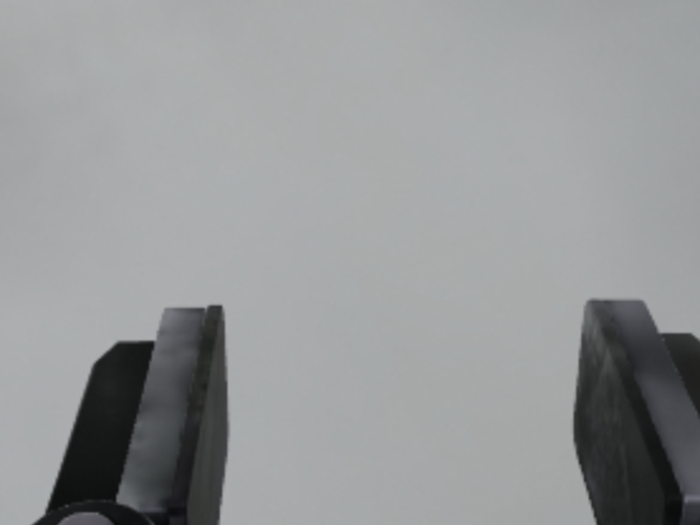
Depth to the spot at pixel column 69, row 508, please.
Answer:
Roughly 9.4 cm.
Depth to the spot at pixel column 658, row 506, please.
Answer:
Roughly 10.3 cm.
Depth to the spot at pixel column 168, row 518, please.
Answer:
Roughly 9.9 cm.
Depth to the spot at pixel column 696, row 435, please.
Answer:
Roughly 10.8 cm.
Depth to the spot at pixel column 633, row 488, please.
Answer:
Roughly 11.2 cm.
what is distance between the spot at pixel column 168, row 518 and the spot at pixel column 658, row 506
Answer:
Roughly 4.4 cm.
